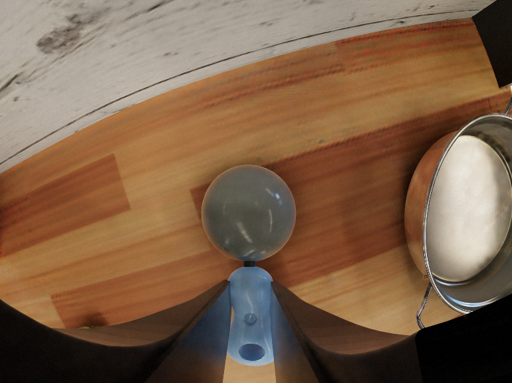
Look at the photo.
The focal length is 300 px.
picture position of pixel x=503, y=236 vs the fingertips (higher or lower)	higher
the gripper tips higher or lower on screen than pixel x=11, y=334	higher
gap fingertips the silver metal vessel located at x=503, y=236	15.3 cm
